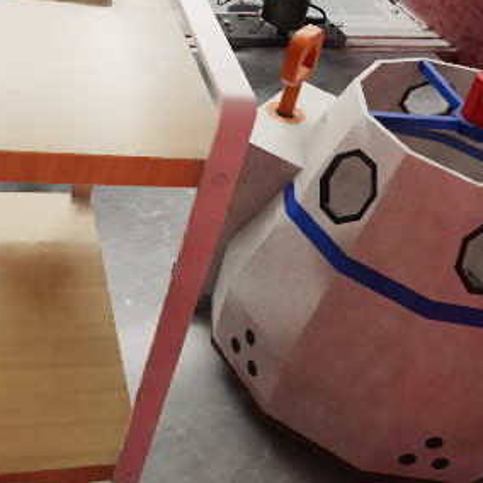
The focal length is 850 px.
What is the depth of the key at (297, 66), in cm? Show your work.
Actual size ~ 7.6 cm
Edge pixels: (281, 117), (312, 25)
Size in pixels = sqrt((312 - 281)**2 + (117 - 25)**2) = 97 px
Depth = focal length * actual size / size in pixels = 850 * 7.6 / 97 = 66.6 cm
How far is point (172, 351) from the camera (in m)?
0.347
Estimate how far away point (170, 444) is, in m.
0.606
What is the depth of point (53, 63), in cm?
32.6
